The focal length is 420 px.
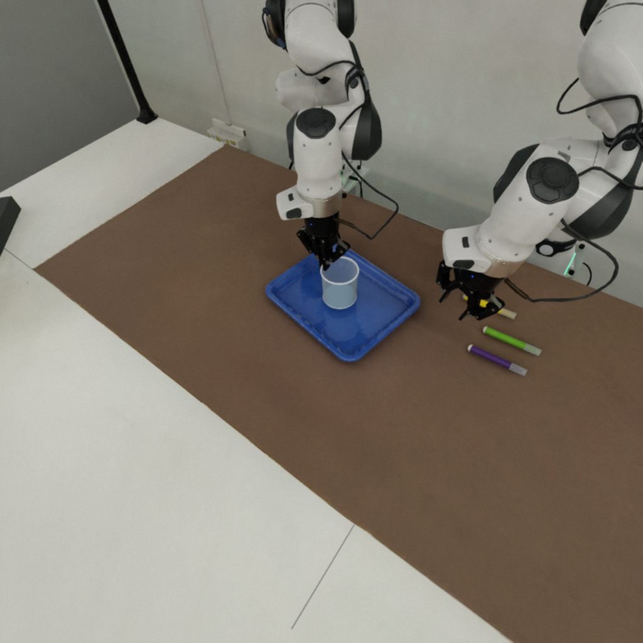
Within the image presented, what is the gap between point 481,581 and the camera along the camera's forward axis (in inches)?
26.70

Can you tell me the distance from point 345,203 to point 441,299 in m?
0.581

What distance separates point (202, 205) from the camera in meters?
1.334

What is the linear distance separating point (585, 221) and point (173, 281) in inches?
37.45

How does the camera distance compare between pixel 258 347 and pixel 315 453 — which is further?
pixel 258 347

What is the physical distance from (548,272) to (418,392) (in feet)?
1.661

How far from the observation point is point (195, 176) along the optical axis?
143.9 centimetres

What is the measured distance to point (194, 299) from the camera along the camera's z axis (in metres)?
1.092

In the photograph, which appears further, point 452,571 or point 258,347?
point 258,347

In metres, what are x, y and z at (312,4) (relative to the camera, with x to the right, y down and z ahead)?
(-0.018, -0.631, 0.825)

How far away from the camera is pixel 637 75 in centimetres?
59.9

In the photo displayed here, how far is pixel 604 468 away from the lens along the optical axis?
0.773 metres

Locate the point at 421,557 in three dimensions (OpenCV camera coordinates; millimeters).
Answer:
(169, 401, 704)

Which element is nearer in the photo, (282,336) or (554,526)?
(554,526)

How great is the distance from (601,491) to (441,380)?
34.0 cm

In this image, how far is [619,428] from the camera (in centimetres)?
81.7

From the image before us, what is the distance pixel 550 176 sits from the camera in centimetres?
54.3
